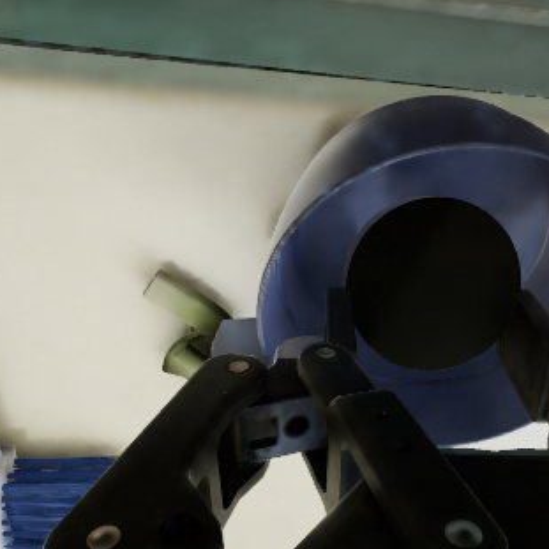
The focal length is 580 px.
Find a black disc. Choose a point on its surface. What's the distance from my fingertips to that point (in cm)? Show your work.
Where the fingertips would meet: at (425, 315), depth ~ 17.3 cm
Black disc: at (442, 251), depth ~ 15.9 cm
Ahead = object depth - fingertip depth = 15.9 - 17.3 = -1.4 cm
Right of the fingertips ~ 0.2 cm
Down from the fingertips ~ -1.7 cm
Distance = sqrt(ahead**2 + right**2 + down**2) = sqrt((-1.4)**2 + 0.2**2 + (-1.7)**2) = 2.2 cm
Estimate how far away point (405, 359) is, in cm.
16.6
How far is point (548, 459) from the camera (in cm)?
10.0
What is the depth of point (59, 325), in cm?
23.1
